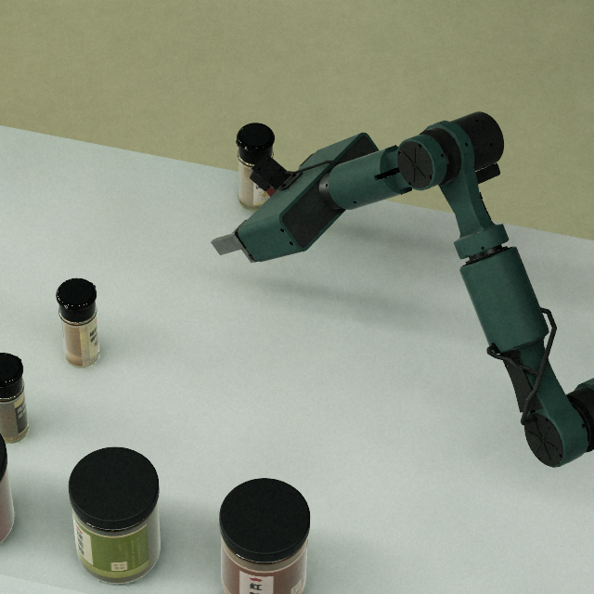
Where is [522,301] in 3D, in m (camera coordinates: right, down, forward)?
(0.213, 0.004, 2.026)

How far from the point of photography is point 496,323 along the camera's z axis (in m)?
2.029

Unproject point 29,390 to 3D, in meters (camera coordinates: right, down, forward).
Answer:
(-0.280, 0.097, 2.240)

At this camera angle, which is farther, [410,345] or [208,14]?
[208,14]

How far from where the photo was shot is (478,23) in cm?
367.2

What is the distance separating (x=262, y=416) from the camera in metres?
2.226

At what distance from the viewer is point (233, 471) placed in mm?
2182

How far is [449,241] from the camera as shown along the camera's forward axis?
237.8 cm

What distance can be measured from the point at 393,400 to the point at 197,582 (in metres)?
0.298

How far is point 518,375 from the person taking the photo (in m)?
2.044

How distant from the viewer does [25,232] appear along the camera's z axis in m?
2.372

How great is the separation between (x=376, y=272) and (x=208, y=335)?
203mm

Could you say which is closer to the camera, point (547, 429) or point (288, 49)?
point (547, 429)

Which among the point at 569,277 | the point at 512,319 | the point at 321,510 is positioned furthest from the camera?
the point at 569,277

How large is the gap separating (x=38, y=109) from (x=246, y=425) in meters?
1.429

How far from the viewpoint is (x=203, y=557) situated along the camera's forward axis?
211.9cm

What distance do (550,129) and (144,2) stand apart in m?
0.736

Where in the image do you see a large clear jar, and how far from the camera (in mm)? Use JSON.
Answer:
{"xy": [122, 556], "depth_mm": 2052}
